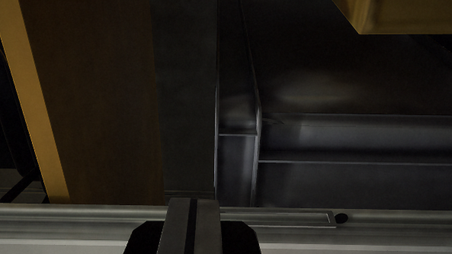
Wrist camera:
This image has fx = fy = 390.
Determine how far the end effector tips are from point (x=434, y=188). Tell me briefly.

About 42.7cm straight-line.

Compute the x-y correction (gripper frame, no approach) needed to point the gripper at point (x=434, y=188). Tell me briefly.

Move the gripper 25.4cm right and 11.3cm down.

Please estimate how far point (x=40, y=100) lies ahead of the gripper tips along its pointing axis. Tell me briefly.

About 26.3cm, forward only.

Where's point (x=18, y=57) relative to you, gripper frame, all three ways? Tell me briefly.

15.6cm left, 3.2cm up and 25.0cm forward to get there.

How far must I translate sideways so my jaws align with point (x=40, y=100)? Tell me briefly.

14.8cm left or so.

